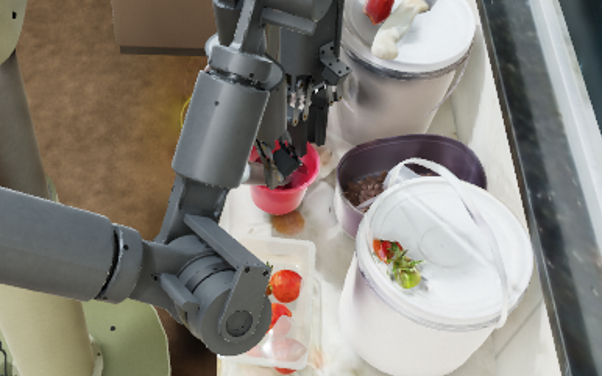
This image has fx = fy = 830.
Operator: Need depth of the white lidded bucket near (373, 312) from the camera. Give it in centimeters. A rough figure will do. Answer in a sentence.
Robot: The distance between the lens and the white lidded bucket near (373, 312) is 93 cm.
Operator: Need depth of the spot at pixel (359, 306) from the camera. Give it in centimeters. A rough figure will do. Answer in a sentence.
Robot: The distance between the lens and the spot at pixel (359, 306) is 96 cm.
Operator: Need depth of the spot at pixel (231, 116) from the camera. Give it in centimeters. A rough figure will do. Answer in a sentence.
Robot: The distance between the lens and the spot at pixel (231, 116) is 72 cm.
